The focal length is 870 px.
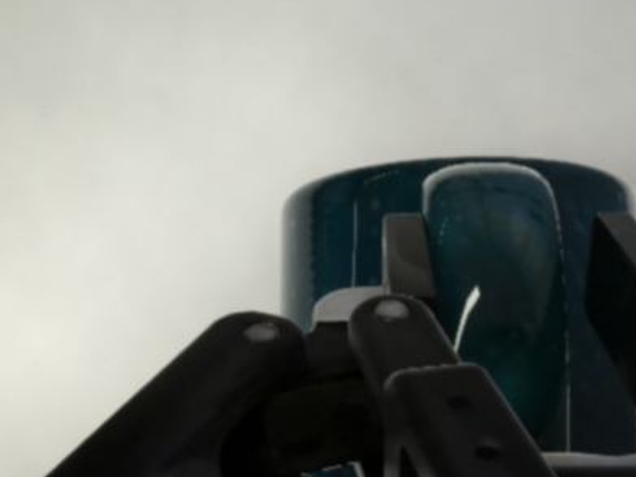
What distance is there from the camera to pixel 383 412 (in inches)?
4.19

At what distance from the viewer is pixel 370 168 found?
0.199 metres

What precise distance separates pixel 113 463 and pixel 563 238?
4.95 inches

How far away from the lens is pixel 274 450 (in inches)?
4.67

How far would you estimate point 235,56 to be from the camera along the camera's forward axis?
29.5cm

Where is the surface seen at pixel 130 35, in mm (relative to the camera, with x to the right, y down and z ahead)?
(-63, -69, 297)

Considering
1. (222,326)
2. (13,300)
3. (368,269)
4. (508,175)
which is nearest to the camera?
(222,326)

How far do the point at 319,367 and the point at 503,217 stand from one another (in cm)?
5.2

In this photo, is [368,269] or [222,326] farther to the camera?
[368,269]

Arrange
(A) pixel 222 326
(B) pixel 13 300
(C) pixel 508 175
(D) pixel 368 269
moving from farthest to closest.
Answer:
(B) pixel 13 300 > (D) pixel 368 269 > (C) pixel 508 175 > (A) pixel 222 326

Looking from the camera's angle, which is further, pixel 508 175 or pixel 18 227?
pixel 18 227

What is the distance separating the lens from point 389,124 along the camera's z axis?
0.290m

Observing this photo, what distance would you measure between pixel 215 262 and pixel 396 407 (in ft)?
0.632

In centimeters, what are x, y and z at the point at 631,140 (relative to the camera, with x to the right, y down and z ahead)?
(10.4, -3.2, 28.7)

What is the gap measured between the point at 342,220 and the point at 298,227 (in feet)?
0.055

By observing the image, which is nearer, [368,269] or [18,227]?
[368,269]

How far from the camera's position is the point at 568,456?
0.097m

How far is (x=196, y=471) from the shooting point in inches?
3.91

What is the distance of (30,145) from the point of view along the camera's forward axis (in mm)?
293

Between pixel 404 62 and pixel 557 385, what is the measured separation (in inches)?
6.58

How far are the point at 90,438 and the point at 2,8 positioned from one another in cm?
24.0

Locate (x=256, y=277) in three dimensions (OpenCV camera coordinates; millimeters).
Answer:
(-20, 13, 285)

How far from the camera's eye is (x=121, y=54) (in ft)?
0.971
